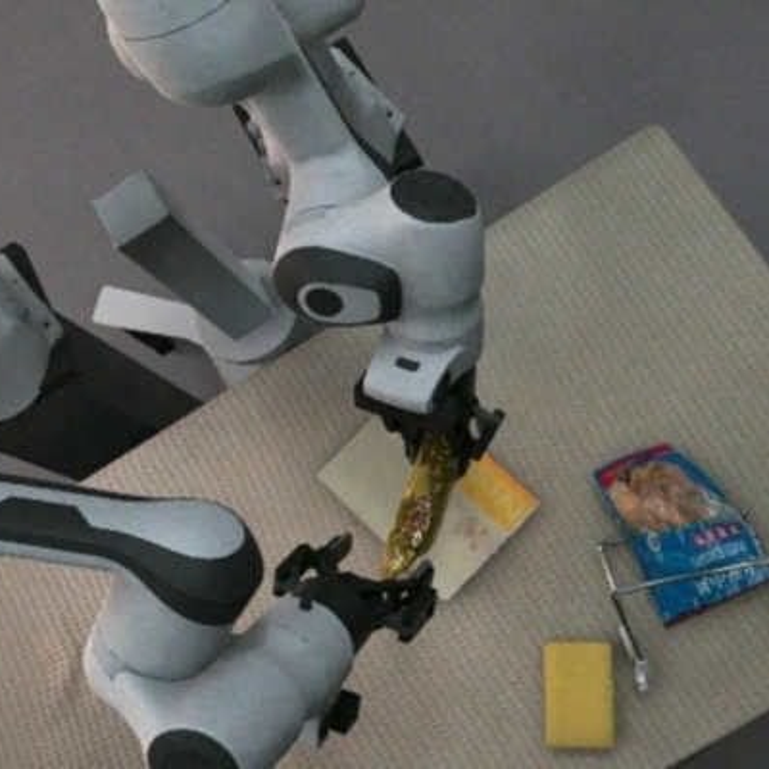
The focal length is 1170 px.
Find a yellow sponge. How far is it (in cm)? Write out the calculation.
Position in the image: (568, 700)
Endpoints: (579, 642), (579, 747)
Span in pixels = 747 - 642 = 105 px
Actual span ≈ 10.6 cm
Depth = focal length · actual span / span in pixels = 1170 · 10.6 / 105 = 118.1 cm
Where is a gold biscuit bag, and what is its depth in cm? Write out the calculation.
Position in the image: (435, 498)
Endpoints: (399, 503), (443, 519)
Span in pixels = √((443 - 399)² + (519 - 503)²) = 47 px
Actual span ≈ 4.7 cm
Depth = focal length · actual span / span in pixels = 1170 · 4.7 / 47 = 117.0 cm
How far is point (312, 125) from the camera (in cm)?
99.5
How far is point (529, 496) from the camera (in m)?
1.30
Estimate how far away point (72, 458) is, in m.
1.62
